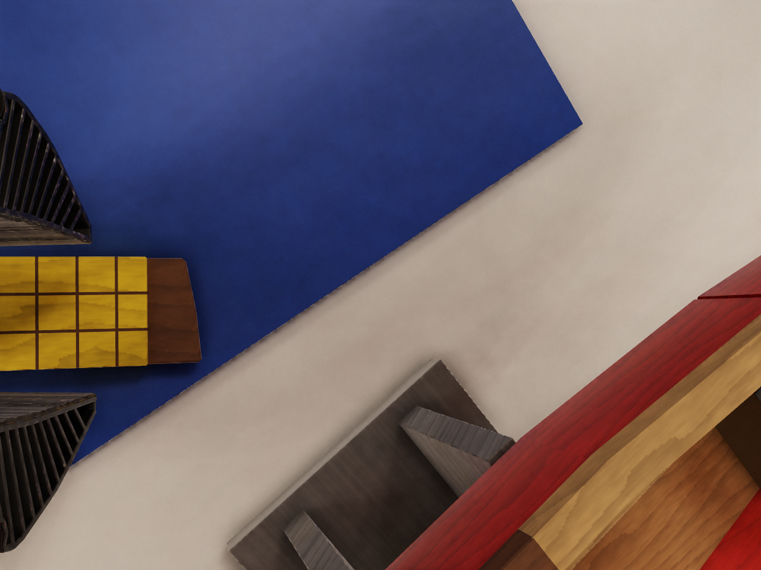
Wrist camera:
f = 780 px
Query: camera image wise should i go up or down to be aiming at the surface at <97, 495>
Result: down
Query: How far must you still advance to be level with the seat?
Result: 2.0 cm
Query: What translation, sideways and vertical only, points the jaws at the seat?
Result: right by 1.2 cm / down by 0.3 cm
Query: I need the offset from my fingertips to the surface at <245, 565> along my own left/right, up/down and forward/back axes.
Result: right by 4.2 cm / down by 7.1 cm / forward by 3.6 cm
Query: fingers -> the surface at <406, 457>: lateral, vertical, depth?
Result: right by 8.8 cm / down by 4.3 cm / forward by 5.3 cm
Query: How far ahead of your fingertips is the surface at <97, 495>, counting only the way the gripper faces?
Result: 3.1 cm
